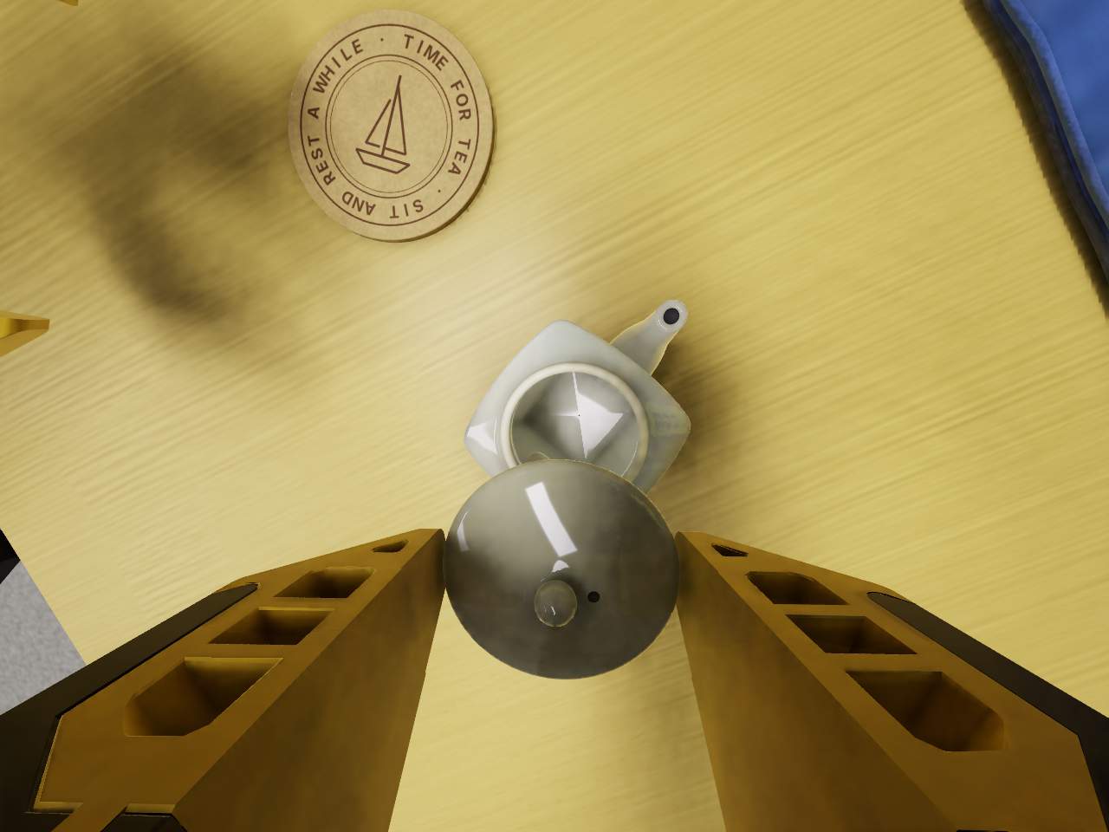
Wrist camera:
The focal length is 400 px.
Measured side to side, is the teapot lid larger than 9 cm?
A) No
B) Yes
A
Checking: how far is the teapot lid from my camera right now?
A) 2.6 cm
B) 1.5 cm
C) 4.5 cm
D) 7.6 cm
D
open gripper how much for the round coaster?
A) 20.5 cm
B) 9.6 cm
B
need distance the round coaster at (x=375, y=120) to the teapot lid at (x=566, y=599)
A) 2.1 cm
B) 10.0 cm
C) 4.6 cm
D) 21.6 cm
D
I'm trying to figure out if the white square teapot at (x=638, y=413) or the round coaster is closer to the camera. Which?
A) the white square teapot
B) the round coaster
A
